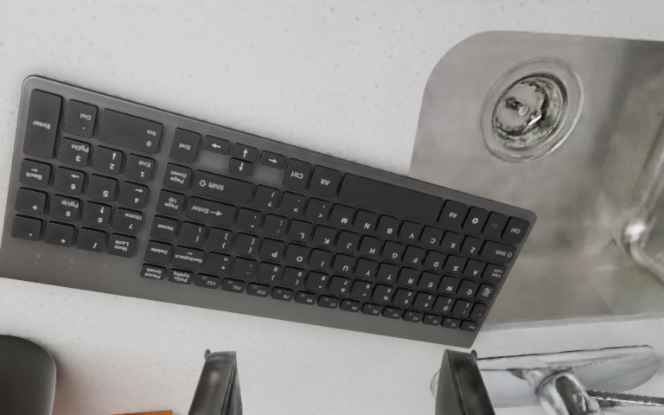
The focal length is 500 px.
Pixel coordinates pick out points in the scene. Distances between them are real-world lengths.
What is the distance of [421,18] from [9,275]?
0.309 m

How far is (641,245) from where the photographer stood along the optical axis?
0.624 metres

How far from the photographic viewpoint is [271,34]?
29.9 centimetres

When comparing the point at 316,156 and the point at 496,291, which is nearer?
the point at 316,156

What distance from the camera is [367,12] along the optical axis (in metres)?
0.303

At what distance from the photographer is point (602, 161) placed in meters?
0.582

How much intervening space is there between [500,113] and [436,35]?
0.272 m

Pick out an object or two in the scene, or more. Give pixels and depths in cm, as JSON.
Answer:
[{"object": "faucet", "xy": [555, 398], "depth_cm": 47.0}, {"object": "black keyboard", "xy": [309, 263], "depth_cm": 36.4}, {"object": "sink", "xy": [541, 97], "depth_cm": 55.8}]

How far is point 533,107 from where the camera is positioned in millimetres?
564

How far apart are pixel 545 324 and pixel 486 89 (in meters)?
0.240

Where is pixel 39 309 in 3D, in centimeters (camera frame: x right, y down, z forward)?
(-21.3, 7.5, 36.4)

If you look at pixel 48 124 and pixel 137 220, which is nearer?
pixel 48 124

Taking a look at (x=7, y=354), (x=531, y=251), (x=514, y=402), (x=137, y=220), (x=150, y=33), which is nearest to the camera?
(x=150, y=33)

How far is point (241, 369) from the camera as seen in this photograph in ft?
1.416

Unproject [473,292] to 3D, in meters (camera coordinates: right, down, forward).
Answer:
(0.116, 0.070, 0.410)

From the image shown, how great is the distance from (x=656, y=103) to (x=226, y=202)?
0.497 m

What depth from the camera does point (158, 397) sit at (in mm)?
429

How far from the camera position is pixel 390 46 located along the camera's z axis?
31.6 cm
